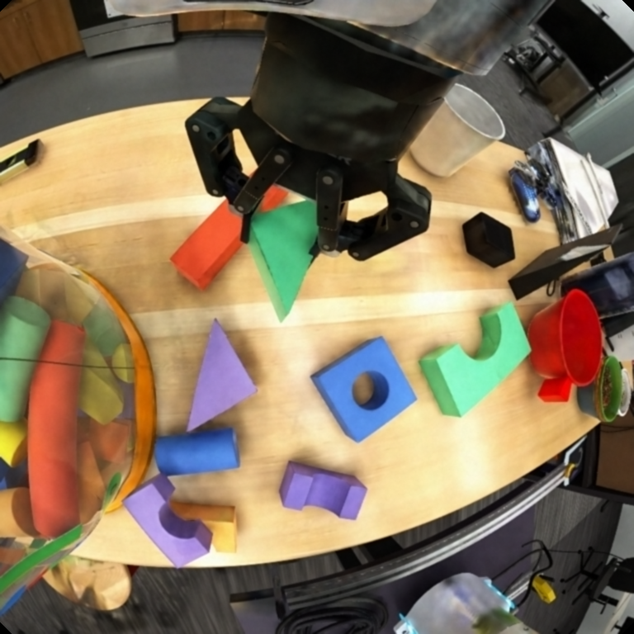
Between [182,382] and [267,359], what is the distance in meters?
0.089

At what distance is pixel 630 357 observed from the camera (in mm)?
383

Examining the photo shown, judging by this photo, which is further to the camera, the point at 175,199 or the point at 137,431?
the point at 175,199

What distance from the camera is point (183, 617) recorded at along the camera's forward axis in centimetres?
94.3

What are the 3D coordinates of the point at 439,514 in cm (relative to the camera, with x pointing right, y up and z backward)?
(15.6, -25.1, -30.6)

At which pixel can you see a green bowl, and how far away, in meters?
[617,393], 0.364 meters

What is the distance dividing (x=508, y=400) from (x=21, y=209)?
724 millimetres

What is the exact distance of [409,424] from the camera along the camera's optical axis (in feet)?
1.043

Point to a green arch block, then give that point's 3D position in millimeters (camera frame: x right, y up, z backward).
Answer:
[465, 385], at (163, -76, -301)

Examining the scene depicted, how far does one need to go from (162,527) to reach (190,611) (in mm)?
1691

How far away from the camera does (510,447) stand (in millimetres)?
345

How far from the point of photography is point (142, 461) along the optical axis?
0.236m

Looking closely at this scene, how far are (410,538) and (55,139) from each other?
2.040 meters

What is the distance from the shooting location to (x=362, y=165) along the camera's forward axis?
4.91 inches

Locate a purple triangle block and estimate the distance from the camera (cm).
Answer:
(233, 377), 25.1 cm

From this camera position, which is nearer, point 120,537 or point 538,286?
point 120,537

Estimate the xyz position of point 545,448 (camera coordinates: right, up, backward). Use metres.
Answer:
(0.370, -0.213, -0.361)

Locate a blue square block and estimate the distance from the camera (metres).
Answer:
(385, 392), 0.285 metres

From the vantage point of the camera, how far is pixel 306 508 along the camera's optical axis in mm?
277

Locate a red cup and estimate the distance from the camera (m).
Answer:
(558, 354), 0.305 m

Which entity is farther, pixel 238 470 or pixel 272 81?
pixel 238 470

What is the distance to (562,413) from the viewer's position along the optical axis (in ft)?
1.252

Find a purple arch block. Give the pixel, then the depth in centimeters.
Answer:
(309, 484), 24.7 centimeters
